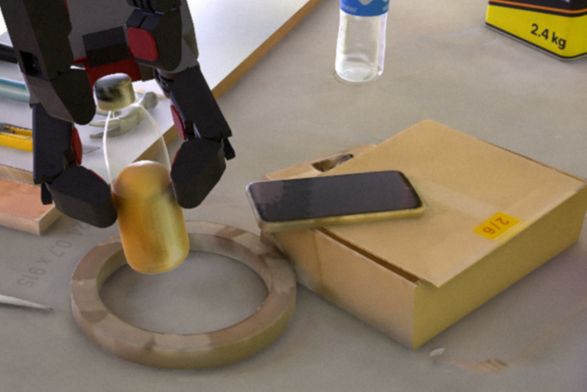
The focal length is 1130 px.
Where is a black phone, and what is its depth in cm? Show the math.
Location: (292, 195)
Edges: (251, 208), (417, 193)
Size in pixels = sqrt((417 - 251)^2 + (208 - 193)^2) = 167 px
True size ≈ 16.6 cm
Depth = focal length * true size / size in pixels = 1130 * 16.6 / 167 = 112.3 cm
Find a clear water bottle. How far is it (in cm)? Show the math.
Location: (355, 25)
Edges: (340, 11), (387, 14)
Size in pixels = sqrt((387 - 340)^2 + (14 - 11)^2) = 47 px
True size ≈ 6.2 cm
Depth = focal length * true size / size in pixels = 1130 * 6.2 / 47 = 149.1 cm
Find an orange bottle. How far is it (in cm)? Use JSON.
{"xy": [154, 237], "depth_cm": 103.1}
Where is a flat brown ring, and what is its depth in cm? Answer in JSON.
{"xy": [155, 343], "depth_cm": 98.5}
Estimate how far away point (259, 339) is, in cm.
100.2
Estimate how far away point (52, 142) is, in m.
1.04
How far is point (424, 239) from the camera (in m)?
1.05
